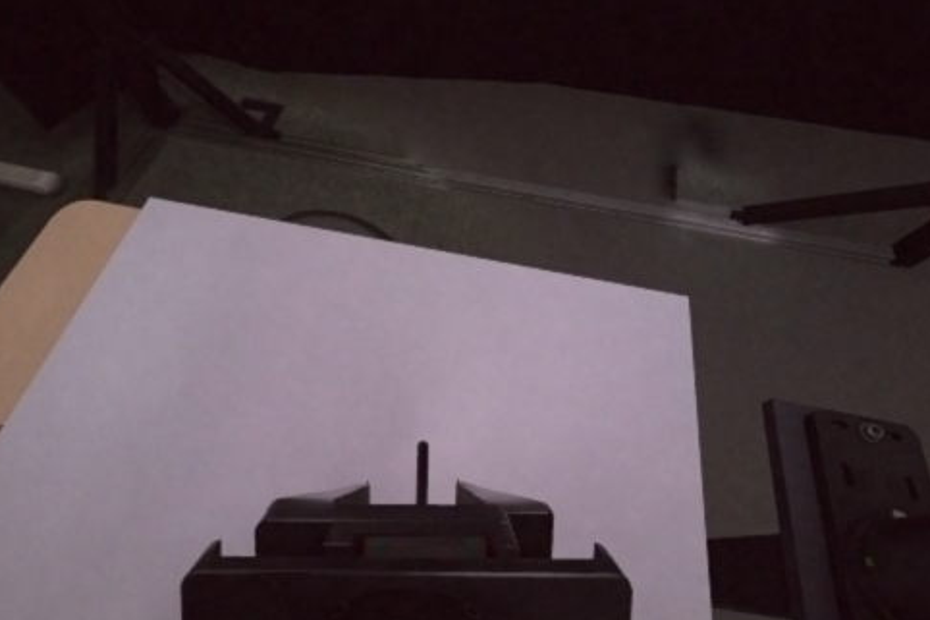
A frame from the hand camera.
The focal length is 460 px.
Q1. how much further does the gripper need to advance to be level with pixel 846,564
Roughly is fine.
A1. about 3 inches

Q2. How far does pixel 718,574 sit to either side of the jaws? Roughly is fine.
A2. right 10 inches

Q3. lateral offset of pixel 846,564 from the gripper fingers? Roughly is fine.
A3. right 10 inches

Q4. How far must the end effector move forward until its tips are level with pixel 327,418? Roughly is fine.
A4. about 5 inches

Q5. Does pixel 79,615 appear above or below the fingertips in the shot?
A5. below

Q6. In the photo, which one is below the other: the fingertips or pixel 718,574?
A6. pixel 718,574

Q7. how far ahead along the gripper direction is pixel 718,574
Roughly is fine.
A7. about 7 inches

